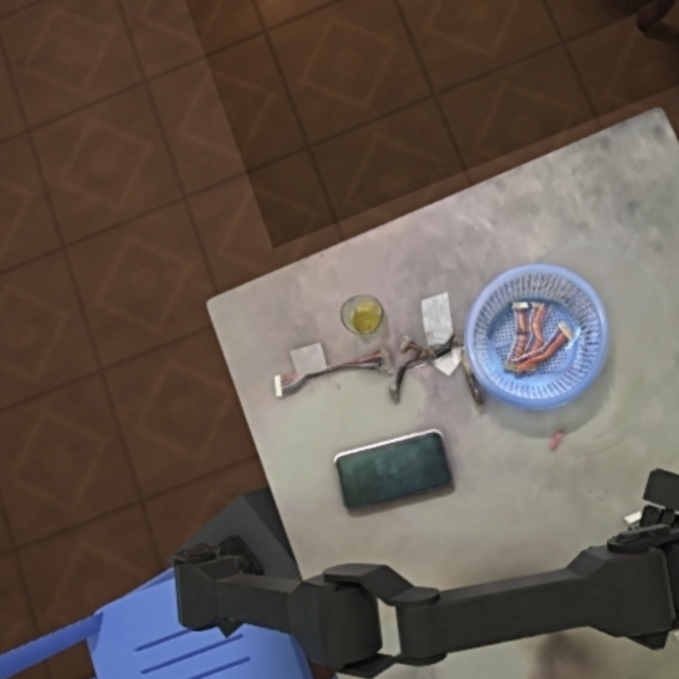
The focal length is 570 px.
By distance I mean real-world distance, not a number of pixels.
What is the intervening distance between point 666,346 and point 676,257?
0.125 meters

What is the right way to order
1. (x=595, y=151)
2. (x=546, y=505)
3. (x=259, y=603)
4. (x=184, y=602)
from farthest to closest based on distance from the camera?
(x=595, y=151) > (x=546, y=505) > (x=184, y=602) > (x=259, y=603)

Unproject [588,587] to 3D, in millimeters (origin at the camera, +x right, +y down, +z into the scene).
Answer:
(200, 201, 427)

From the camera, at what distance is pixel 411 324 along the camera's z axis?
81.0 cm

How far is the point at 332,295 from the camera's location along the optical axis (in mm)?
845

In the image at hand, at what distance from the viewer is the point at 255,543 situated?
82.5 centimetres

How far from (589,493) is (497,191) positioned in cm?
44.3

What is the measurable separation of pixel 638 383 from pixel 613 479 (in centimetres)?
13.6

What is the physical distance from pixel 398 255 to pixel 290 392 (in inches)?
9.88

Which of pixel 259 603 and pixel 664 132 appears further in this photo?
pixel 664 132

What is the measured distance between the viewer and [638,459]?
706 millimetres

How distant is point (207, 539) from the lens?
2.765ft

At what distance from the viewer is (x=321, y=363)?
0.828 m

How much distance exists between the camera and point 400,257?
82.8 cm

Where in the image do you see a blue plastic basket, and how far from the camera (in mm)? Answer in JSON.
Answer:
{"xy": [475, 357], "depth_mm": 736}

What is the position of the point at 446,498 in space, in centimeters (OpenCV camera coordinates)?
(14.9, 22.0, 76.4)

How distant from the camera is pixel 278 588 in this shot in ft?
1.867

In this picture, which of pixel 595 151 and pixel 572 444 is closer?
pixel 572 444

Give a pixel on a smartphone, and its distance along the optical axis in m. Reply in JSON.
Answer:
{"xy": [362, 483], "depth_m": 0.784}
